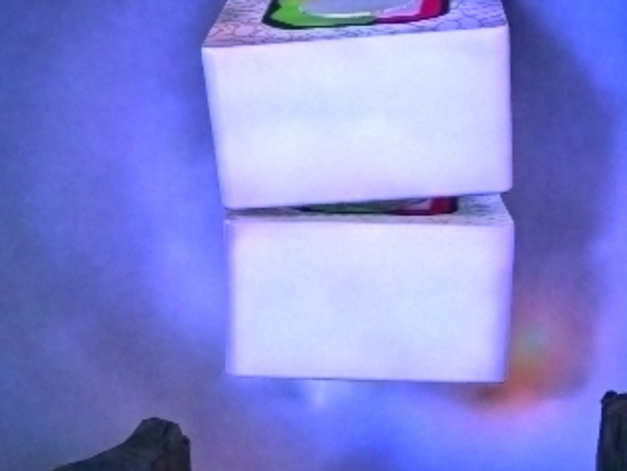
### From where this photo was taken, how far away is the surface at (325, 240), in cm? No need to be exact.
It's roughly 15 cm from the lens.

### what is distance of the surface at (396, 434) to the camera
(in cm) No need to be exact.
Its depth is about 19 cm.

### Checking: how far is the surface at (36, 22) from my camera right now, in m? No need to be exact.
Its depth is about 0.17 m.

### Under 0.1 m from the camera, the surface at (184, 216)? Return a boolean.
False

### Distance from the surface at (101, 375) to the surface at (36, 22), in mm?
I get 52 mm.

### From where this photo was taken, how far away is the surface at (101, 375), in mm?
The surface at (101, 375) sits about 183 mm away.

